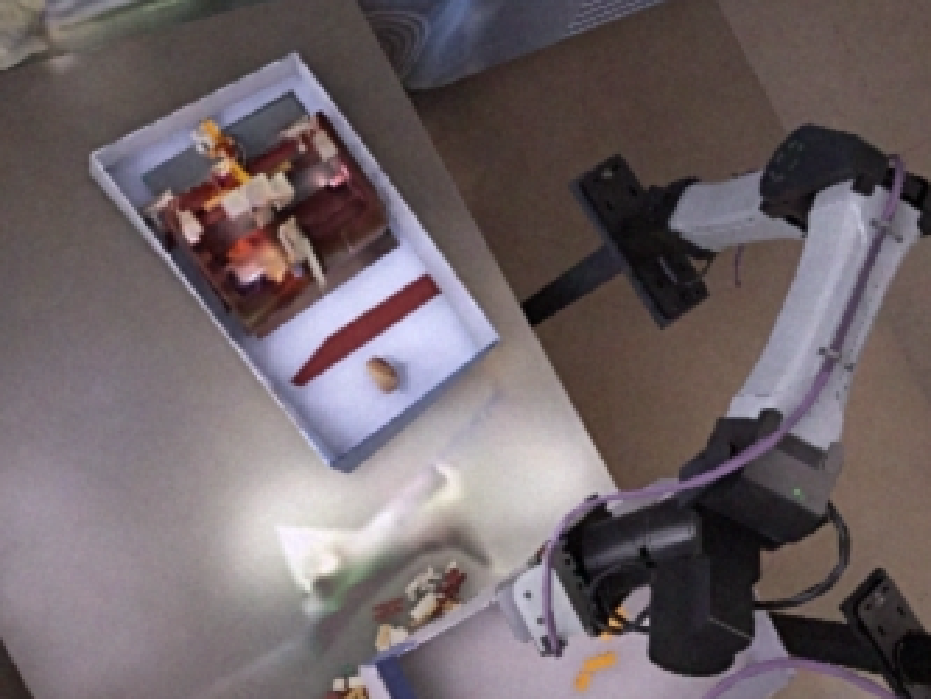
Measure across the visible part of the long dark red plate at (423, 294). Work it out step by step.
True size ~ 18.7 cm
Endpoints: (290, 377), (434, 282)
Size in pixels = sqrt((434 - 290)**2 + (377 - 282)**2) = 173 px
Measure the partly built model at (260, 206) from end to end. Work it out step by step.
True size ~ 20.6 cm
Endpoints: (201, 121), (324, 297)
Size in pixels = sqrt((324 - 201)**2 + (297 - 121)**2) = 215 px
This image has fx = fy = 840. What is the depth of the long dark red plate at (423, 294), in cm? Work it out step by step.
Depth = focal length * true size / size in pixels = 840 * 18.7 / 173 = 90.8 cm
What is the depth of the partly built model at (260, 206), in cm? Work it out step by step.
Depth = focal length * true size / size in pixels = 840 * 20.6 / 215 = 80.5 cm
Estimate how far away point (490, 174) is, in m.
1.52
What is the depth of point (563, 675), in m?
0.77
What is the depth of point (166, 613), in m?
0.80
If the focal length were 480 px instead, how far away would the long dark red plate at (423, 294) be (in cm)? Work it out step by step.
Depth = focal length * true size / size in pixels = 480 * 18.7 / 173 = 51.9 cm
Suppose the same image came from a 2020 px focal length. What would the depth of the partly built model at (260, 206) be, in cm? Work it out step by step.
Depth = focal length * true size / size in pixels = 2020 * 20.6 / 215 = 193.5 cm
